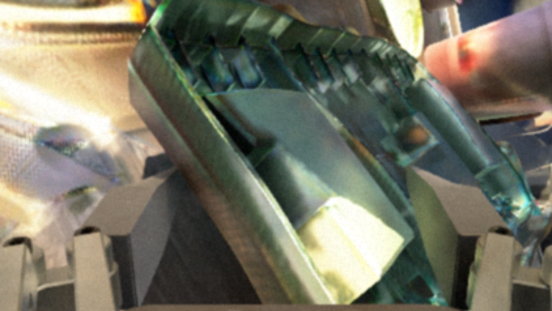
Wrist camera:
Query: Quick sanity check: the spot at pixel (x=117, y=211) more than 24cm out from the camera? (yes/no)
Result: no
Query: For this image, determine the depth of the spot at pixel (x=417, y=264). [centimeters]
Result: roughly 21.6cm
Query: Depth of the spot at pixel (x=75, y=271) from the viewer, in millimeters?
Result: roughly 95mm
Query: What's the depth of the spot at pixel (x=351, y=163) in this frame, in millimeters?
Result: roughly 191mm
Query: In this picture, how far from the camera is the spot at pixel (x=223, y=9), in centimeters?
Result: roughly 20.0cm
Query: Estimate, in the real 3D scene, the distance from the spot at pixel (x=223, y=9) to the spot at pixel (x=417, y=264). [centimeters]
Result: roughly 12.4cm
